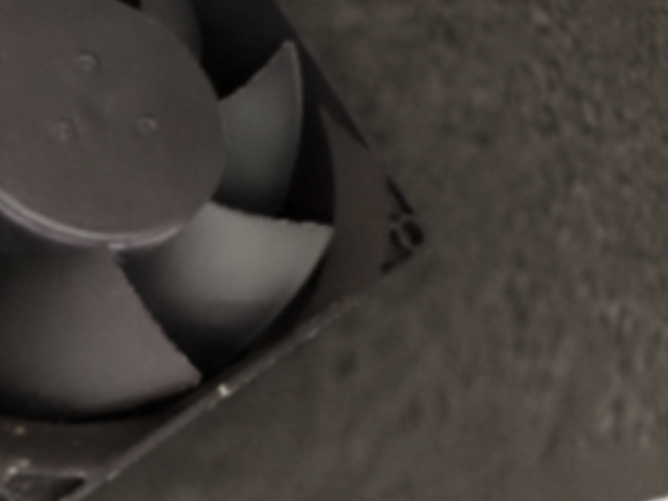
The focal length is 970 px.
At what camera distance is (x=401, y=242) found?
178mm

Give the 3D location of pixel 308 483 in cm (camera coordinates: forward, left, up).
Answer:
(18.2, 0.3, -4.0)

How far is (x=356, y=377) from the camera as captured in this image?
0.642 ft

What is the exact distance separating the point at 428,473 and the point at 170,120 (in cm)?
8.6

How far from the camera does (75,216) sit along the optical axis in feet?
0.475

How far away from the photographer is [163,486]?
16.7cm

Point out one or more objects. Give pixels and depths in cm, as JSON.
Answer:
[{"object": "cooling fan", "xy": [3, 152], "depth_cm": 14.2}]

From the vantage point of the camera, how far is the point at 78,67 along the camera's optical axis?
153 mm

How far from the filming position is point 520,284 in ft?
0.763

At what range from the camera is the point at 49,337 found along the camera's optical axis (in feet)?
0.479

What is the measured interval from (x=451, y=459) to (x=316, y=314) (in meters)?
0.054

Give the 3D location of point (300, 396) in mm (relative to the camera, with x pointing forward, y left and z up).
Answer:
(187, 5, -26)

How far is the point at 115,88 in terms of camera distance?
0.510ft
